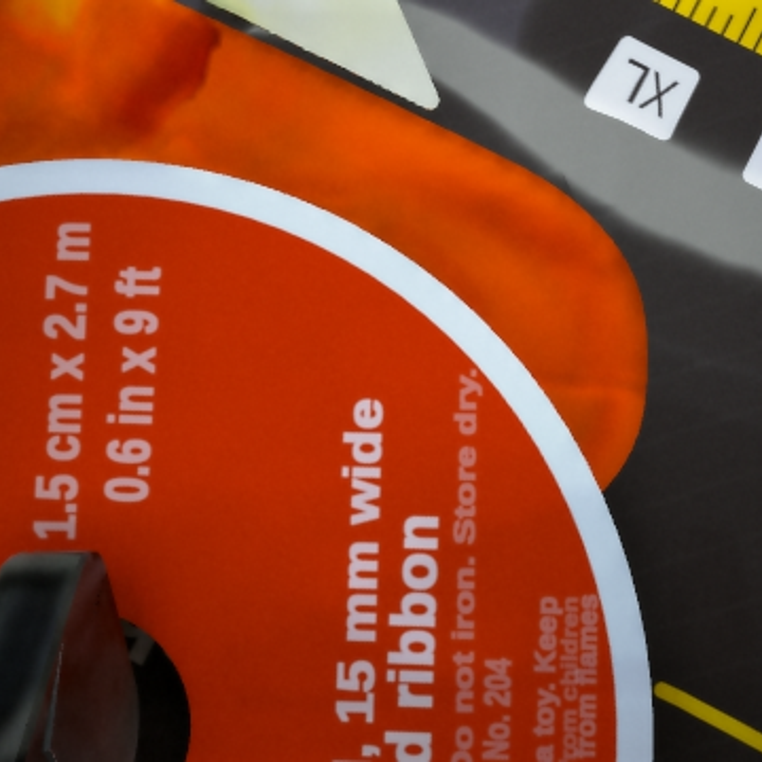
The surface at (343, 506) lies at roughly 10.9 centimetres from the camera.
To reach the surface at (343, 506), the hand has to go left.
